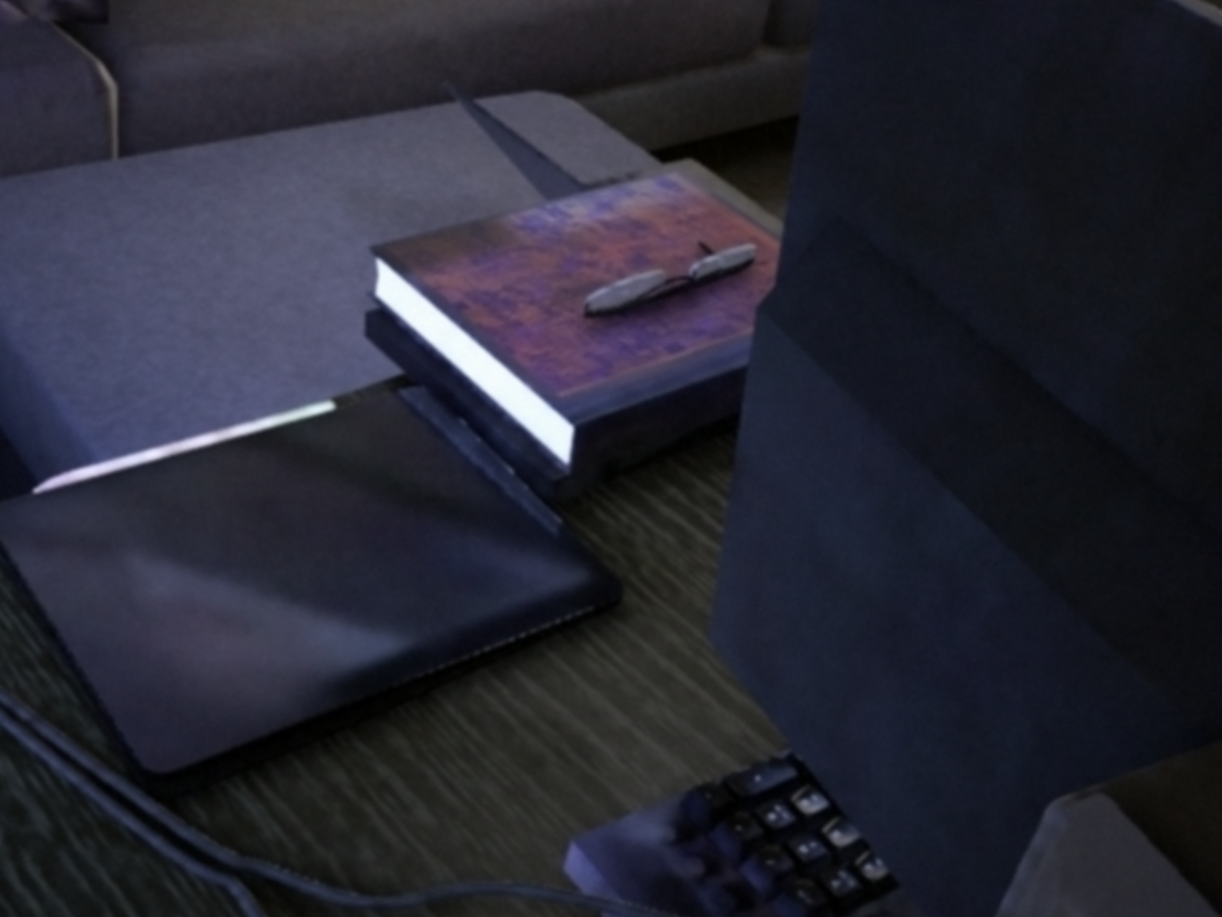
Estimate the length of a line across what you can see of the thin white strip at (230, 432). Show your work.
Physical size: about 16.2 cm
Endpoints: (38, 486), (335, 403)
Size in pixels = sqrt((335 - 38)^2 + (486 - 403)^2) = 308 px
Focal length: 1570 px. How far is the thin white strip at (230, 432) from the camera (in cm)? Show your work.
Depth = focal length * physical size / size in pixels = 1570 * 16.2 / 308 = 82.6 cm
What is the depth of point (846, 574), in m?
0.511
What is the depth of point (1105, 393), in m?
0.418
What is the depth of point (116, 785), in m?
0.646
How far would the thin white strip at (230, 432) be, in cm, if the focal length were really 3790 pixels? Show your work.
Depth = focal length * physical size / size in pixels = 3790 * 16.2 / 308 = 199.3 cm
